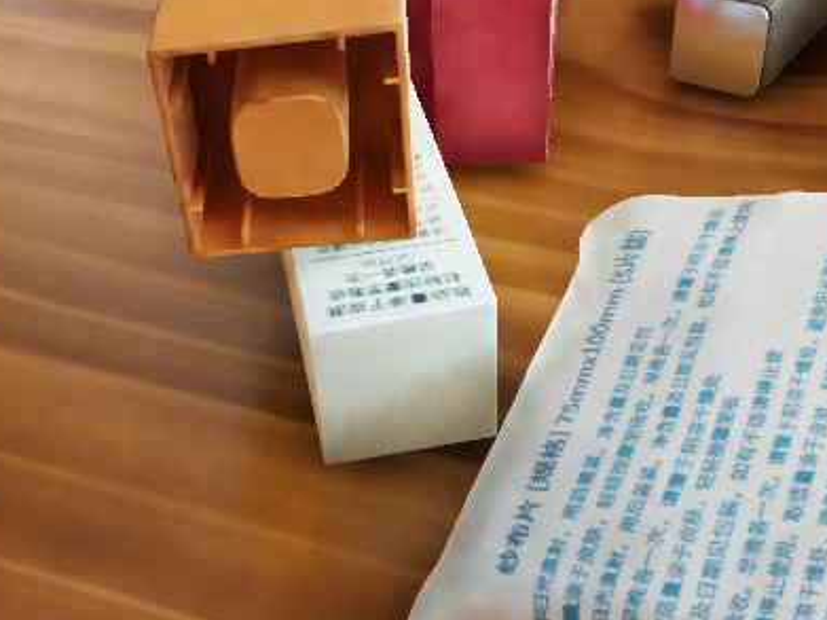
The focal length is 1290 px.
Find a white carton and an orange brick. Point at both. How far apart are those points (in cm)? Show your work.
White carton: pixel (436, 333), depth ≈ 16.7 cm
Orange brick: pixel (282, 168), depth ≈ 16.9 cm
Gap in the image plane ≈ 3.0 cm
Depth gap = 16.9 − 16.7 = 0.2 cm
Total distance = √(gap in the image plane² + depth gap²) = √(3.0² + 0.2²) = 3.0 cm
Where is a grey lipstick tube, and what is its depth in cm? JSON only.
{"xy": [739, 53], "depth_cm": 22.7}
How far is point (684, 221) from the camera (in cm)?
16.9
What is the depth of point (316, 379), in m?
0.171
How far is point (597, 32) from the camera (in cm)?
25.6
